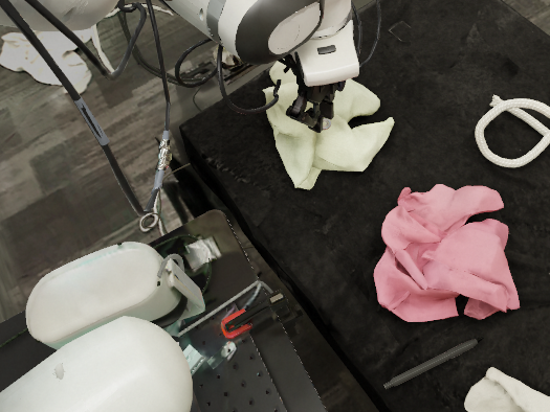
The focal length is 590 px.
<question>If you measured from the camera, would the pink cloth at x=462, y=251 or the white rope at x=529, y=157 be closer? Answer in a sentence.</question>
<answer>The pink cloth is closer.</answer>
<question>Tell me the distance between the white rope at x=529, y=157 and the pink cloth at x=462, y=251. Tell me briefly.</question>
<answer>221 millimetres or so.</answer>
<question>The pink cloth at x=462, y=251 — how wide is it in reality? Tell me briefly.</question>
<answer>Approximately 156 millimetres.</answer>
